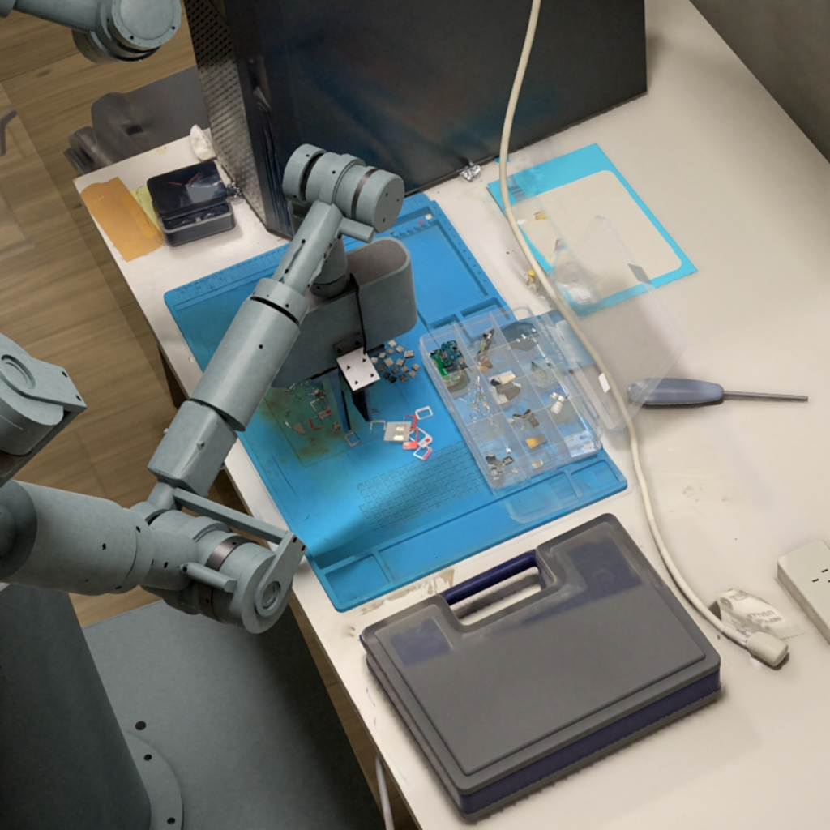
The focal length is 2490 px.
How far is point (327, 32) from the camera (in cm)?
238.1
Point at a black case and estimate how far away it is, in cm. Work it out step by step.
Pixel: (168, 198)
Endpoints: (154, 214), (227, 192)
Span in pixels = sqrt((227 - 154)^2 + (214 - 192)^2) = 76 px
Actual span ≈ 7.9 cm
Depth = focal length * actual span / span in pixels = 2490 * 7.9 / 76 = 258.8 cm
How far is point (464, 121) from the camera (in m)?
2.550
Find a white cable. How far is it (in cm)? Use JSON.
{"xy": [769, 651], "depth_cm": 215.1}
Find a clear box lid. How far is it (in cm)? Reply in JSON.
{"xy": [582, 291], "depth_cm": 238.2}
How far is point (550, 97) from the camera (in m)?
2.587
